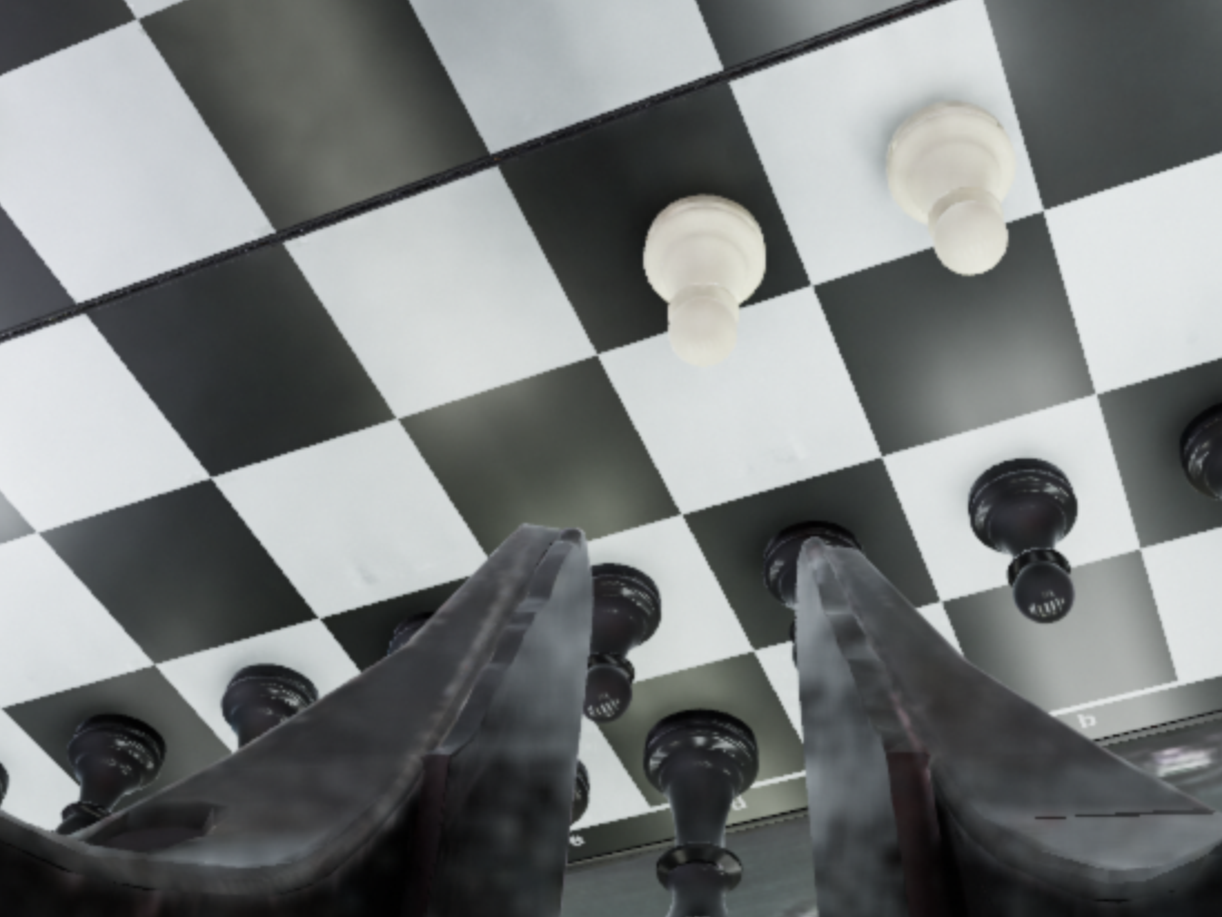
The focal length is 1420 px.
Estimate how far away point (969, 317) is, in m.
0.19
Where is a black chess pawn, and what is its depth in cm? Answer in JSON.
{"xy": [1220, 452], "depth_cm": 19.8}
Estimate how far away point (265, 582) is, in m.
0.23
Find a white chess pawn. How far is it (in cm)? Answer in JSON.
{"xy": [722, 250], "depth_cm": 17.9}
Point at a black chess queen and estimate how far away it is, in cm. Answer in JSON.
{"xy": [702, 751], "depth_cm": 23.7}
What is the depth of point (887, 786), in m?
0.09
